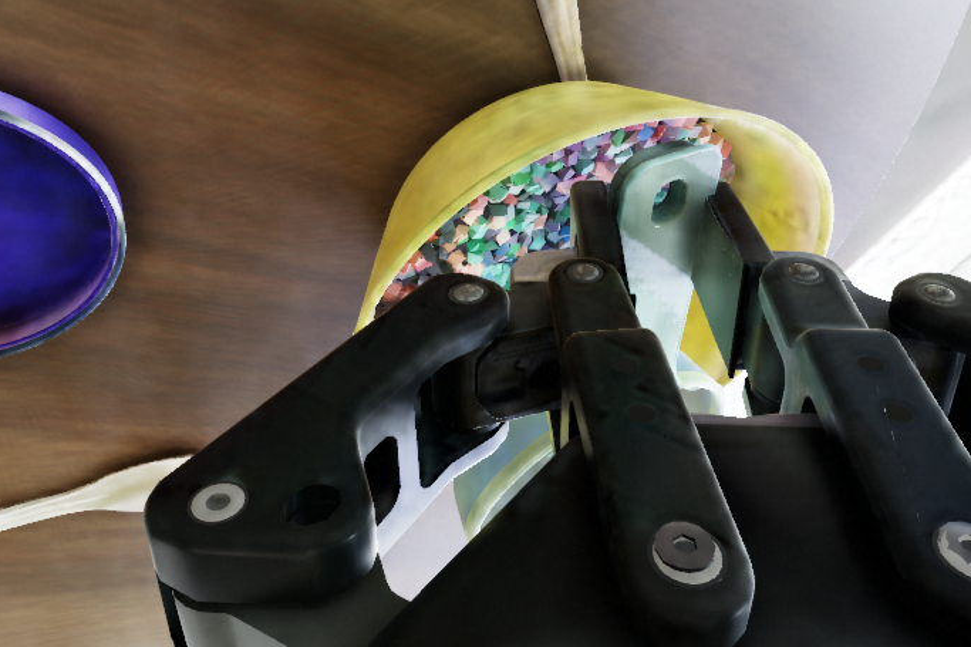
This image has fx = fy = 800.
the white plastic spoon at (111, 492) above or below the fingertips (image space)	below
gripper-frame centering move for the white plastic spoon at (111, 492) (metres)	0.199 left, 0.177 down
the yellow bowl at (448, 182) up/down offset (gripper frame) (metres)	0.015 down
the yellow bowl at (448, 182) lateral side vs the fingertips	left
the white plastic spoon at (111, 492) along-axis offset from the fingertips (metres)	0.104
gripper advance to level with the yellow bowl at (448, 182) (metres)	0.057
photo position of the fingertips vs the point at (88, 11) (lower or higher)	lower
